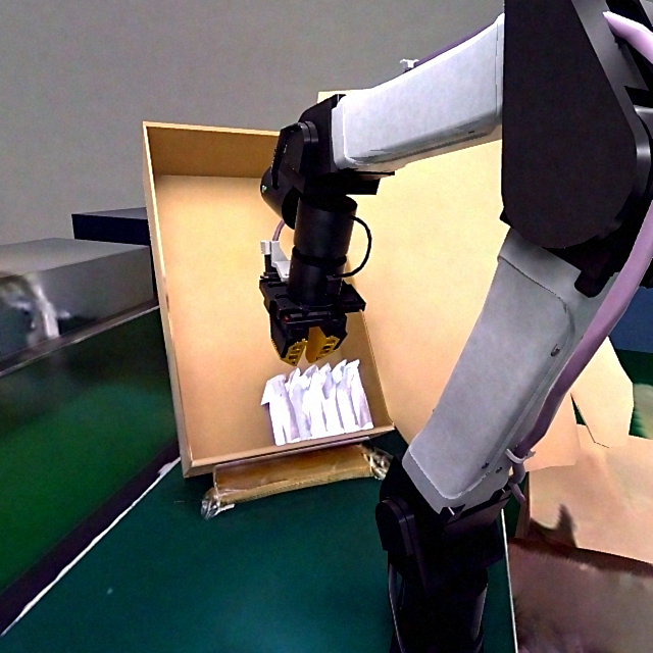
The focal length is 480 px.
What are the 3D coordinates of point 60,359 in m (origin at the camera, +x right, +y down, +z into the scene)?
(-0.532, 0.066, 0.957)

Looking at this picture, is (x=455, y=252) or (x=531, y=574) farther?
(x=531, y=574)

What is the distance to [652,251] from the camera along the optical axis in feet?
0.594

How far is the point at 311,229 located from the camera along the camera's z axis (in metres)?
0.445

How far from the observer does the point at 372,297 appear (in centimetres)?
68.0

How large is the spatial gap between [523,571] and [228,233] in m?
0.784

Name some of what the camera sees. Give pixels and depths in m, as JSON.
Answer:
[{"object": "white packet", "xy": [277, 399], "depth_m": 0.641}]

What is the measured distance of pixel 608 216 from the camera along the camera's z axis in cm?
19.1

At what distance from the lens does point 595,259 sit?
8.34 inches

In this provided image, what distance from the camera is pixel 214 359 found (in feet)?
2.224

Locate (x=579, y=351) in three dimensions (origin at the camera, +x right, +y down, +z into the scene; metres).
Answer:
(0.109, 0.011, 0.207)

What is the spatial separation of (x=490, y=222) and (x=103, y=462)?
0.673 m

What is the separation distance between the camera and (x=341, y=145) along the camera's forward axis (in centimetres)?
37.4

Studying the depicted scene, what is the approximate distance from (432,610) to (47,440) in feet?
1.897

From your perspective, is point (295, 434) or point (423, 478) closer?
point (423, 478)

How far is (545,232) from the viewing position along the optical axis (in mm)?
216

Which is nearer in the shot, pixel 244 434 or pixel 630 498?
pixel 244 434

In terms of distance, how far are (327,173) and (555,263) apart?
21.9cm
